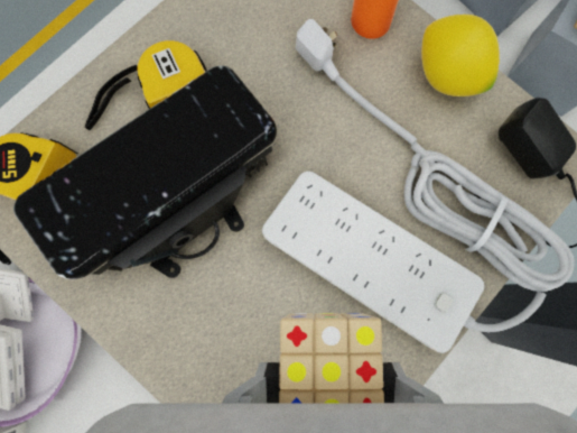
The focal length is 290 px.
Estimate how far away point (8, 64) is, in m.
1.138
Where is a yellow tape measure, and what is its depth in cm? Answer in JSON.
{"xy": [167, 68], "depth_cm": 29.7}
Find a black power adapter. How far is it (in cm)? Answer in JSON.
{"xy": [533, 146], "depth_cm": 29.6}
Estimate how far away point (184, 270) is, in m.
0.306
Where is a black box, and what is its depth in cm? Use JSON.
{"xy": [102, 200], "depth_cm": 25.1}
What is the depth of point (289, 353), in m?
0.158
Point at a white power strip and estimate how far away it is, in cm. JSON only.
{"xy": [444, 289], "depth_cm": 28.3}
